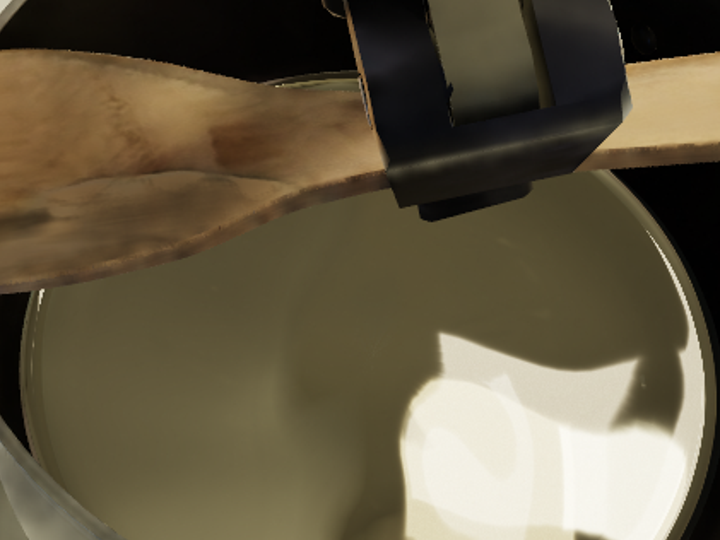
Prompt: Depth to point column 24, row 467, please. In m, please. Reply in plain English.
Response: Maybe 0.210m.

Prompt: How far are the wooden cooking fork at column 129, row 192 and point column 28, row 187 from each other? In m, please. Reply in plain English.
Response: About 0.019m.

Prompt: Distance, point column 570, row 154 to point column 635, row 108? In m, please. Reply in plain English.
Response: Approximately 0.099m.

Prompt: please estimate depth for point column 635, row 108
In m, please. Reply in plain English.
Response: Close to 0.251m.

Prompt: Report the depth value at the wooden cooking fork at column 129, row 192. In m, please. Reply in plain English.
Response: 0.233m or so.

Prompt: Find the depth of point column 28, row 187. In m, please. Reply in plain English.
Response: Looks like 0.233m.

